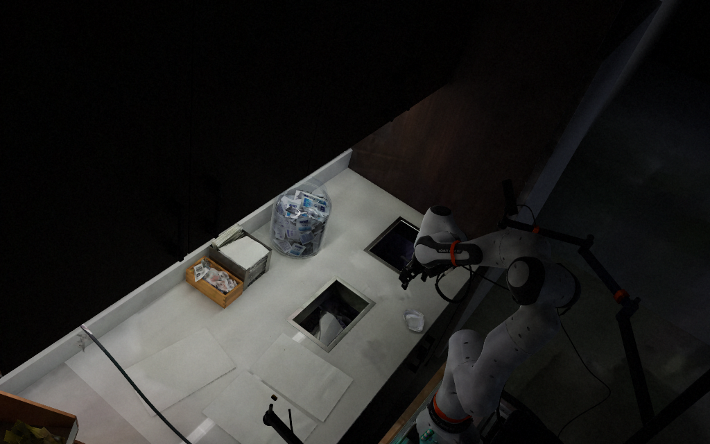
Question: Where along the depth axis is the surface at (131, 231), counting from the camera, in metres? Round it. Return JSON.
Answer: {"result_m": 1.1}

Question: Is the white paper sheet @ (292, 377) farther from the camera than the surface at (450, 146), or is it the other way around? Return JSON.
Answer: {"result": "surface at (450, 146)"}

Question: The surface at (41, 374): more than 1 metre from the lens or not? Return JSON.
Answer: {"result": true}

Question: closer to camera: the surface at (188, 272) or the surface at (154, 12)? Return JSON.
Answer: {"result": "surface at (154, 12)"}

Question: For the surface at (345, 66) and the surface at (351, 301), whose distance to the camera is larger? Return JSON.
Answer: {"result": "surface at (351, 301)"}

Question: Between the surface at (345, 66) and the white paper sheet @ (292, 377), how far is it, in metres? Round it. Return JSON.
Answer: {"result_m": 1.0}

